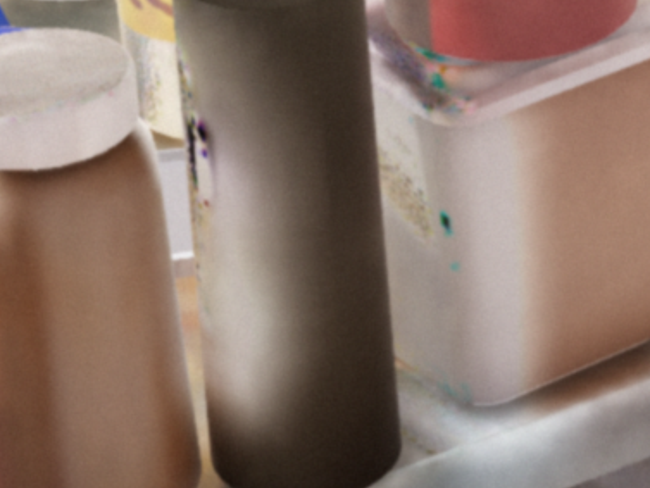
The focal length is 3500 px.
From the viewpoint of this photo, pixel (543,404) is 1.33 metres away.
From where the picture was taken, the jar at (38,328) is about 1.21 metres away.
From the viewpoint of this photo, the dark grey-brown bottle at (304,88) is 1.19 metres away.
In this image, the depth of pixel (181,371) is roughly 1.26 metres.
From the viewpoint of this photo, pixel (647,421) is 1.35 metres away.
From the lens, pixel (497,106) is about 1.25 metres away.
